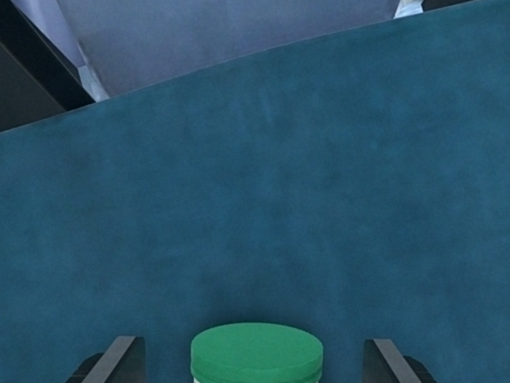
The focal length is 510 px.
Would pixel 64,147 remain out ahead of the end effector after it moves 3 cm forward? yes
Compute the distance along the gripper's forward axis from the finger tips to pixel 38,108. (in cm) Digits only. 24.6
Needed: the hand-frame displacement taking the fingertips to pixel 155,276. (in cm) left by 3.6, up by 1.9, forward by 4.0
From the wrist cam's point of view, where is pixel 64,147 relative to the gripper's aim, horizontally and vertically? (in cm) left by 6.9, up by 6.4
